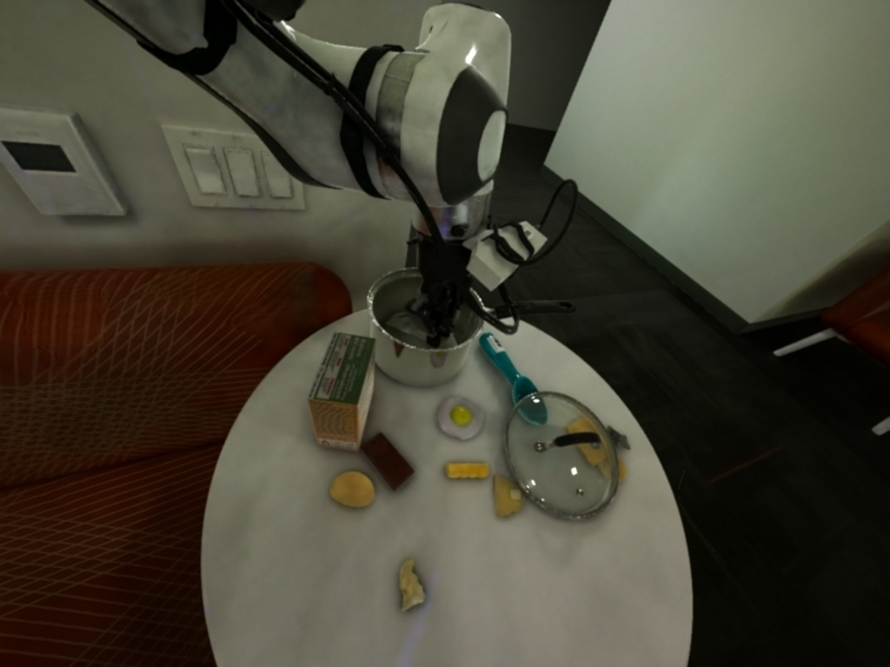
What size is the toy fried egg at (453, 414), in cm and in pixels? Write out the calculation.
Real size ≈ 6.7 cm
Opposite edges: (438, 407), (480, 428)
Apparent size = √((480 - 438)² + (428 - 407)²) = 47 px
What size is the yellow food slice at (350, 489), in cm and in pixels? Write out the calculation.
Real size ≈ 5.0 cm
Opposite edges: (330, 489), (374, 489)
Apparent size = 374 - 330 = 44 px
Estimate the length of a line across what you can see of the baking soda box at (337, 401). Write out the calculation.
Real size ≈ 14.4 cm
Opposite edges: (327, 447), (353, 335)
Apparent size = √((353 - 327)² + (447 - 335)²) = 115 px
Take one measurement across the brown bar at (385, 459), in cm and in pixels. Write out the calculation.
Real size ≈ 6.8 cm
Opposite edges: (370, 439), (404, 482)
Apparent size = √((404 - 370)² + (482 - 439)²) = 55 px
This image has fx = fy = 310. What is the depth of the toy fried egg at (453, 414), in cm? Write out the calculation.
Depth = focal length · real size / apparent size = 310 · 6.7 / 47 = 44.2 cm
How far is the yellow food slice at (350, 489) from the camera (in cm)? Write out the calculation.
Depth = focal length · real size / apparent size = 310 · 5.0 / 44 = 35.2 cm
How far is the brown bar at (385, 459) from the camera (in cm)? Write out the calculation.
Depth = focal length · real size / apparent size = 310 · 6.8 / 55 = 38.3 cm
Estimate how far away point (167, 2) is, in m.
0.125
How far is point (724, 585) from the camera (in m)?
1.040
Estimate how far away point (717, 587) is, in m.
1.032
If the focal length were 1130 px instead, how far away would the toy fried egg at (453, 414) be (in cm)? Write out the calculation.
Depth = focal length · real size / apparent size = 1130 · 6.7 / 47 = 161.1 cm
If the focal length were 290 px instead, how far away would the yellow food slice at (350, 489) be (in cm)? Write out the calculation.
Depth = focal length · real size / apparent size = 290 · 5.0 / 44 = 33.0 cm
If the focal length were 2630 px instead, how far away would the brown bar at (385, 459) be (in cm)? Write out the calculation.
Depth = focal length · real size / apparent size = 2630 · 6.8 / 55 = 325.2 cm
